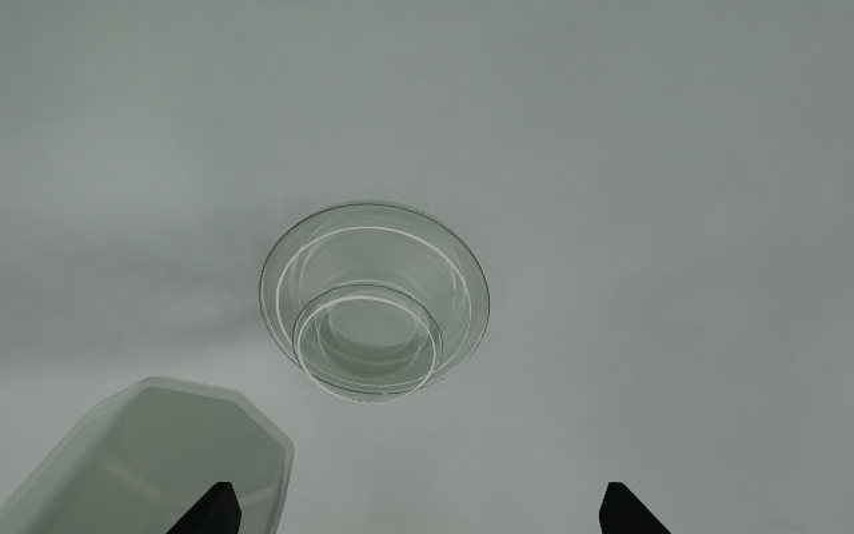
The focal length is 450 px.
[request] How do I get my jaws over to the clear jar lid seen at (358, 306)? Need all three directions. [centimeters]
[reply] The fingertips will meet the clear jar lid seen at (358, 306) after a gripper-frame move of 2.2 centimetres to the left, 1.2 centimetres up and 6.1 centimetres forward.
[request] Tell me how to nudge the arm so it's aiming right at point (703, 218). [centimeters]
[reply] To face point (703, 218) head-on, the hand should translate 11.9 centimetres to the right and 2.5 centimetres up.
[request] How much farther forward along the approach axis is point (461, 166) than the fingertips? [centimeters]
[reply] Along the tool axis, point (461, 166) sits beyond the tool tip by 11.0 centimetres.
[request] Where is point (59, 387) left-right relative to the gripper fingers, and how far? [centimeters]
[reply] The lateral offset of point (59, 387) from the gripper fingertips is 19.7 centimetres to the left.
[request] Need the left-right offset of point (461, 166) wrt the fingertips. [centimeters]
[reply] The horizontal offset in the image from the tool tip to point (461, 166) is 1.5 centimetres to the right.
